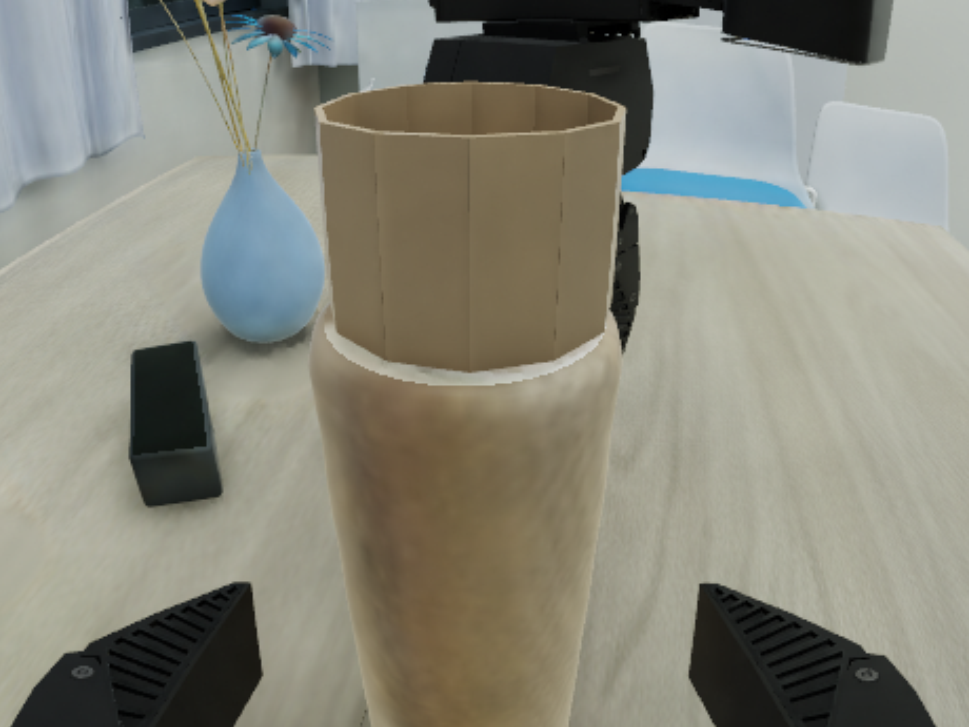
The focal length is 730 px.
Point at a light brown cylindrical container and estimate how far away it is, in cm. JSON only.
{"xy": [475, 692], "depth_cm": 15.9}
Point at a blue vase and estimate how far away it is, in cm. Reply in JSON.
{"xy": [266, 251], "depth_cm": 43.6}
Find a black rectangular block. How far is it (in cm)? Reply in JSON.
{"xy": [167, 462], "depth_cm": 32.4}
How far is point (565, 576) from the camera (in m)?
0.151
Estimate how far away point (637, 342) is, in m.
0.489
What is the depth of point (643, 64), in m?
0.266
